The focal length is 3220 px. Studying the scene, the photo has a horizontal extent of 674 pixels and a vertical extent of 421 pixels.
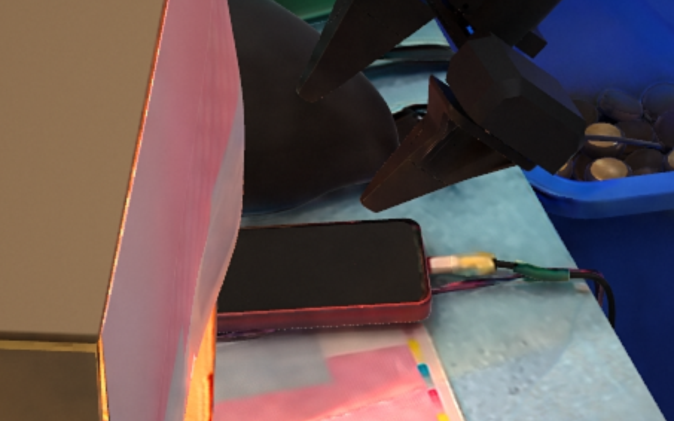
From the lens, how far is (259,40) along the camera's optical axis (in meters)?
1.81

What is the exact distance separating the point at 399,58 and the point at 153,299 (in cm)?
70.0

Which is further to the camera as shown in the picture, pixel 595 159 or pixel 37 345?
pixel 595 159

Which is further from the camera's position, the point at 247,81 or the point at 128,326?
the point at 247,81

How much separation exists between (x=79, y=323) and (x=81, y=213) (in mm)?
58

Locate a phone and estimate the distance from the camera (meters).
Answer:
(274, 259), 1.765 meters

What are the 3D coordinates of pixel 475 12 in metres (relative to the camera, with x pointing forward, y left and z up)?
(1.435, -0.062, 0.088)

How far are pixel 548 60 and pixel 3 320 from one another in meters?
1.28

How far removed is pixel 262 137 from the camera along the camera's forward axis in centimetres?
178.9

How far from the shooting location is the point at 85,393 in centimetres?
111.7

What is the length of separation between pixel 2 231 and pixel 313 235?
0.65m

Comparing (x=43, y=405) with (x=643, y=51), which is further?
(x=643, y=51)

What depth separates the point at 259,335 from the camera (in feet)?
5.70

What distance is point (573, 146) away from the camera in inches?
55.40

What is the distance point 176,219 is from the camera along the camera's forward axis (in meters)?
1.27

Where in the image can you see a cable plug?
[456, 264]

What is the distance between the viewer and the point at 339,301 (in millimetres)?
1738

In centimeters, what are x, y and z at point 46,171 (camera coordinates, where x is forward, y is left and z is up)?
(116.9, 10.5, 1.4)

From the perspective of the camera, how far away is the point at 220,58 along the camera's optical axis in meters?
1.37
